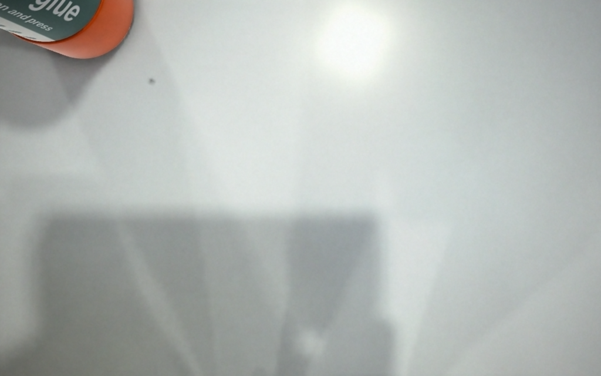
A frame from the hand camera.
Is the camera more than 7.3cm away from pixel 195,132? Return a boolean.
True

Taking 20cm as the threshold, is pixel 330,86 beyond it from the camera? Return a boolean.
False

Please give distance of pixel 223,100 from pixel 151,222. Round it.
4cm.

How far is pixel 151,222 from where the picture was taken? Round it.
16cm.

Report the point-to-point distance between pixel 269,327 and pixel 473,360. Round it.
6cm.

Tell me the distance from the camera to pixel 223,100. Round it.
16cm.

